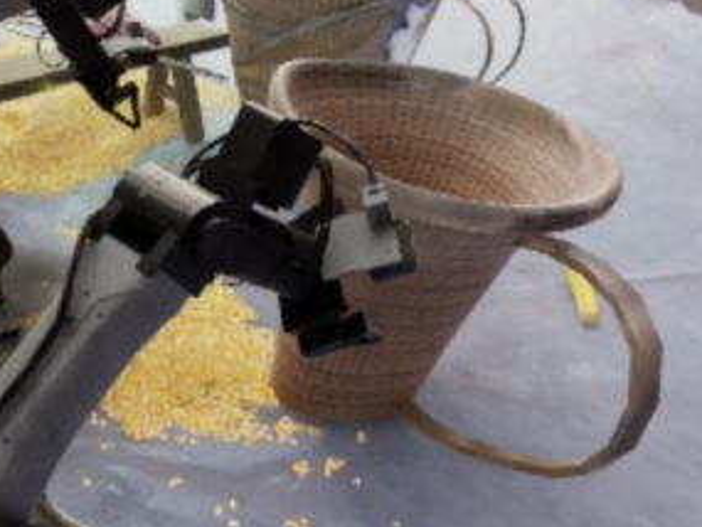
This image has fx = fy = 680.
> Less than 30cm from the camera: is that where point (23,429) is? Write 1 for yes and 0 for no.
0
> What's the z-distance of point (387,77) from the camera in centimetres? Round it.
115
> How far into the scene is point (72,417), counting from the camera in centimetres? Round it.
43
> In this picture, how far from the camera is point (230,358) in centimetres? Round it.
112
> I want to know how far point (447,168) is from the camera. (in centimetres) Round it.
114
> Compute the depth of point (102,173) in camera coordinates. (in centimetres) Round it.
163
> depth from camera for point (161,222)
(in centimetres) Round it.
43
